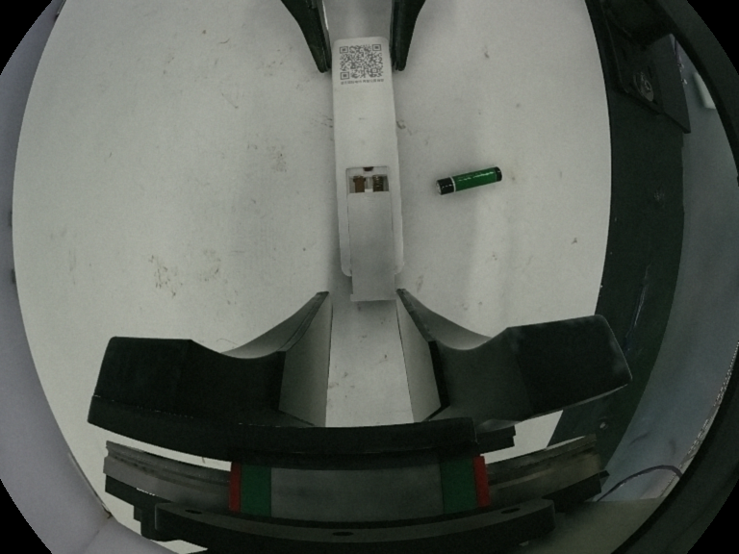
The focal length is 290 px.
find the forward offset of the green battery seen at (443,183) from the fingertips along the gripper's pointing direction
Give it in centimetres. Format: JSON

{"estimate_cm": 5.8}

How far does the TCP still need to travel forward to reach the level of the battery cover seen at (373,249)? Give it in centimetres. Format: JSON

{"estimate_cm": 2.6}

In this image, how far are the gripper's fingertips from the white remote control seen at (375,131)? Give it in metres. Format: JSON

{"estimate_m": 0.087}

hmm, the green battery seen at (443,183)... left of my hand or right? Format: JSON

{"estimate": "right"}

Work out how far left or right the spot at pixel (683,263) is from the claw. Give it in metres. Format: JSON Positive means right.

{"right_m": 0.348}

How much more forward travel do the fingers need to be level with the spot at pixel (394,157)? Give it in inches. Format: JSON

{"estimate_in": 2.3}

